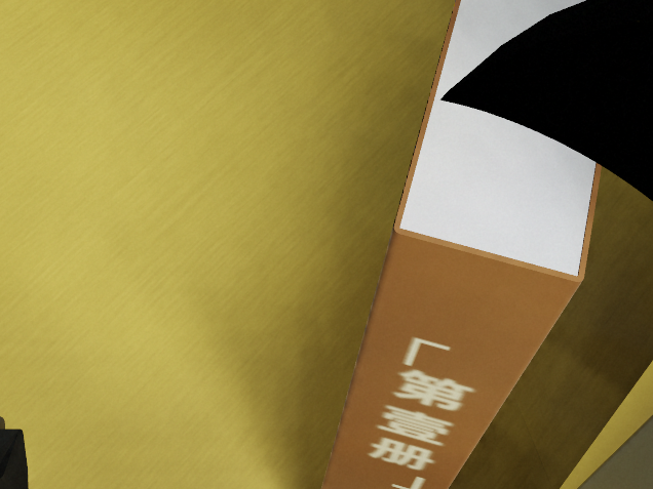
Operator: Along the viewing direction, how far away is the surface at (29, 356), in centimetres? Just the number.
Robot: 47.5
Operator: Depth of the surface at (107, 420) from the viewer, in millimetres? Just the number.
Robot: 463
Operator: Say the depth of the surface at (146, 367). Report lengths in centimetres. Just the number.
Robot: 47.7
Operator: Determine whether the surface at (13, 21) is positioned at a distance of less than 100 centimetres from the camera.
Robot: yep
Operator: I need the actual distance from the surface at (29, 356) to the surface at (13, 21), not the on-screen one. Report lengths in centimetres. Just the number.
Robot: 20.5
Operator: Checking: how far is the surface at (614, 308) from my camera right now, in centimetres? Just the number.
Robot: 51.5
